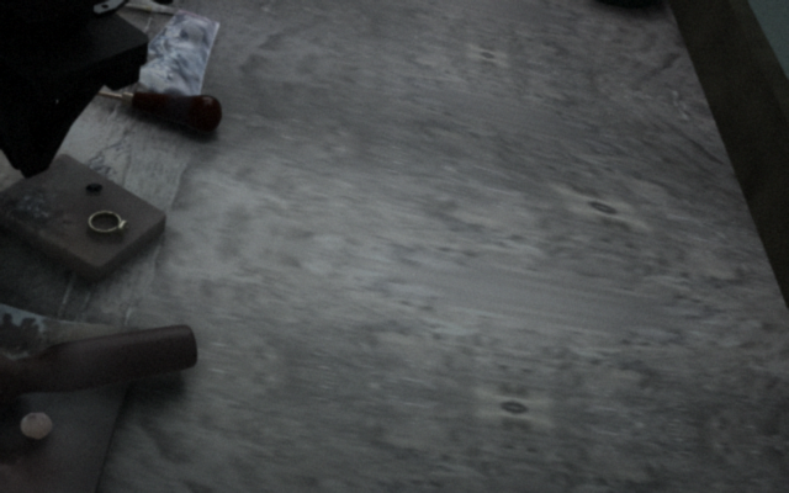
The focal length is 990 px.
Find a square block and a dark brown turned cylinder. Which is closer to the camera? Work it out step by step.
Square block: pixel (53, 211), depth ~ 54.2 cm
Dark brown turned cylinder: pixel (128, 359), depth ~ 46.5 cm
Compare the depths: 46.5 < 54.2
Answer: dark brown turned cylinder
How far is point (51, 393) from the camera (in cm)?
46.4
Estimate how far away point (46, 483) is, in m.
0.43
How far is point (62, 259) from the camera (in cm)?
52.9
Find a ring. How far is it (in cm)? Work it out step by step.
Position in the image: (115, 231)
Edges: (87, 223), (127, 223)
Apparent size = 127 - 87 = 40 px
Physical size ~ 2.1 cm
Depth = focal length * physical size / apparent size = 990 * 2.1 / 40 = 52.0 cm
